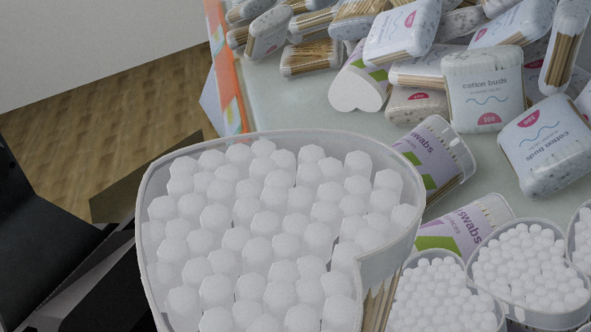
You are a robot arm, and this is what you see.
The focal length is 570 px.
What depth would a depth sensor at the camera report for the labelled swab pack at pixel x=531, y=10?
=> 452 millimetres.
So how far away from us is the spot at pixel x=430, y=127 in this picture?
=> 443 millimetres.
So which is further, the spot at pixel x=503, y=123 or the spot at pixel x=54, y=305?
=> The spot at pixel x=503, y=123.
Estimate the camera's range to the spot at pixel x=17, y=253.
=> 191 millimetres.
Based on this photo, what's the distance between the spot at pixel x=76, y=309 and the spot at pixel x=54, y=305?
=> 15 millimetres.
